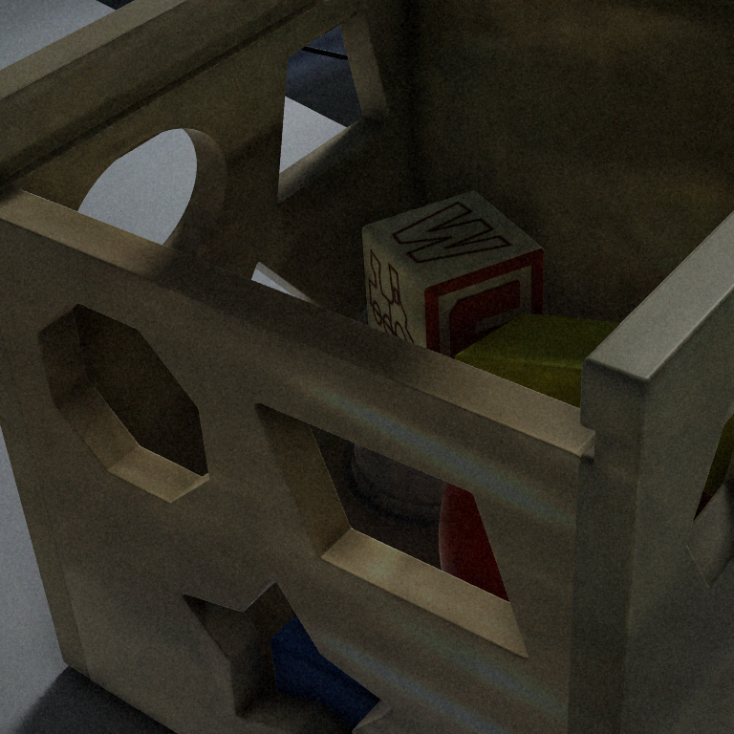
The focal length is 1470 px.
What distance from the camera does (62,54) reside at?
0.267 metres

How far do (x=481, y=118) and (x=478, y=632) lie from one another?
15.4 cm

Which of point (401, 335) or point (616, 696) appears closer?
point (616, 696)

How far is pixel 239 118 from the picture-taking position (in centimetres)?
30.8

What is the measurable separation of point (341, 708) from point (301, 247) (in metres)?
0.109

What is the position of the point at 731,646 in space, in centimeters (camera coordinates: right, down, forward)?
(6.4, 4.9, 26.0)

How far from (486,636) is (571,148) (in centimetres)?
14.3

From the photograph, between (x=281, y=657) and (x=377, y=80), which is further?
(x=377, y=80)

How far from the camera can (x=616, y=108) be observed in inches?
12.74

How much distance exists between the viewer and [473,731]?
0.247 meters

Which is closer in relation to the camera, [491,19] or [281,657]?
[281,657]

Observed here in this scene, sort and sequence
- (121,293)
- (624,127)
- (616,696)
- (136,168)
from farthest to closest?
(136,168), (624,127), (121,293), (616,696)

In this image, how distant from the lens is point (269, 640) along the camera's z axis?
1.090 ft

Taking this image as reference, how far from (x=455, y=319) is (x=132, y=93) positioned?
8.4 centimetres

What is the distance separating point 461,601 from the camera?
0.781ft

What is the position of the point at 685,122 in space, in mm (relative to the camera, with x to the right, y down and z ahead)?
(68, -52, 315)

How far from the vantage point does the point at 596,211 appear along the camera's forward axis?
1.124 feet

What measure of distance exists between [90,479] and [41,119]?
6.9 centimetres

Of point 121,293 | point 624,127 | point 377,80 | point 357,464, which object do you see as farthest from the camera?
point 357,464

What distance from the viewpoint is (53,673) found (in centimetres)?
33.8

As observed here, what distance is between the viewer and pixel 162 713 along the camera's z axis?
0.319m

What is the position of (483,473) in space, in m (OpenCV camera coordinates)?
(0.017, 0.015, 0.210)

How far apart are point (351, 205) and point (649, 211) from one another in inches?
2.78
